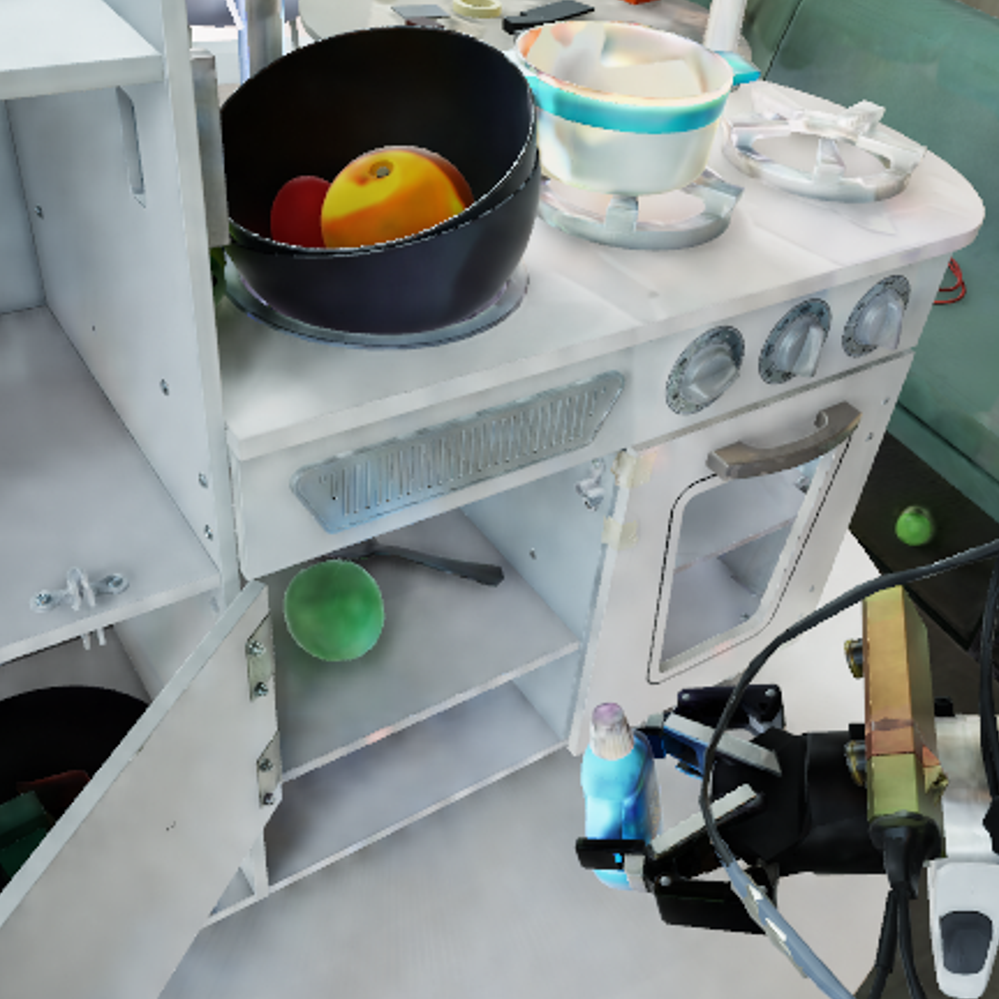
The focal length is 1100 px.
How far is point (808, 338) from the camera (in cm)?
66.4
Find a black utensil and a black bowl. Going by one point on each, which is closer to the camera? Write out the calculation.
Black utensil: pixel (357, 551), depth ≈ 80.1 cm
Black bowl: pixel (387, 290), depth ≈ 51.2 cm
Compare the depths: 51.2 < 80.1
Answer: black bowl
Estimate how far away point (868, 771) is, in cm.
47.1
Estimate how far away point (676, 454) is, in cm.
67.0
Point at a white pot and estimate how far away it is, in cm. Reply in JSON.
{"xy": [609, 135], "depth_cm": 59.8}
